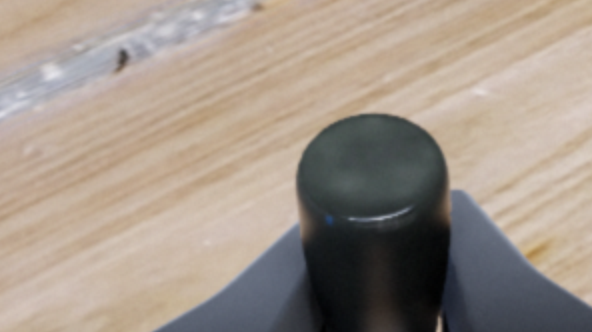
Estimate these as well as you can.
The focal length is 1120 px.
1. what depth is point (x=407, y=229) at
3.9 inches
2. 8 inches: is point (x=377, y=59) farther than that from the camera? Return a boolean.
true
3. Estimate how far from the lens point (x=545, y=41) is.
13.8 inches
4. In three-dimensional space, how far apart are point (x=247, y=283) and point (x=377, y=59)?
9.9 inches
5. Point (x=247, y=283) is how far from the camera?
4.2 inches
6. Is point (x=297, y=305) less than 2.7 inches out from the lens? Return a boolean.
false
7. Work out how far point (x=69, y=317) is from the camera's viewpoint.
11.9 inches
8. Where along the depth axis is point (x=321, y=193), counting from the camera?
3.9 inches
